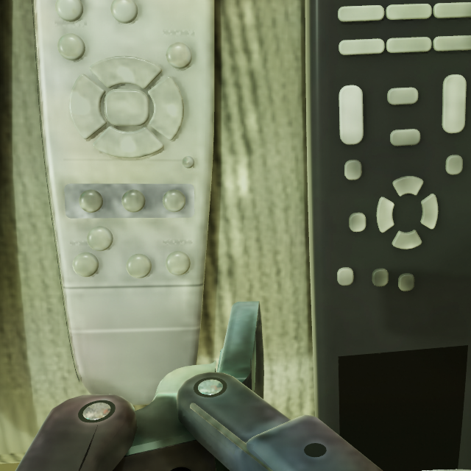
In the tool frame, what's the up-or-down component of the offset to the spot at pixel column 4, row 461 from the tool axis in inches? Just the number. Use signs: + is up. -3.4
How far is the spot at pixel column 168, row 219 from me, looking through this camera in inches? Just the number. 7.2
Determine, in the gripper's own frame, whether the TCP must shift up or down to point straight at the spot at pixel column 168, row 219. up
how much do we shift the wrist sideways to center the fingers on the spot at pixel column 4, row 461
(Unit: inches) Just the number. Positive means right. -5.6
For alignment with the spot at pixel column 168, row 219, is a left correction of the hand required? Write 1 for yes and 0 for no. 1
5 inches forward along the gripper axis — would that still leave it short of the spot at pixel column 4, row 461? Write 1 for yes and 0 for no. 0
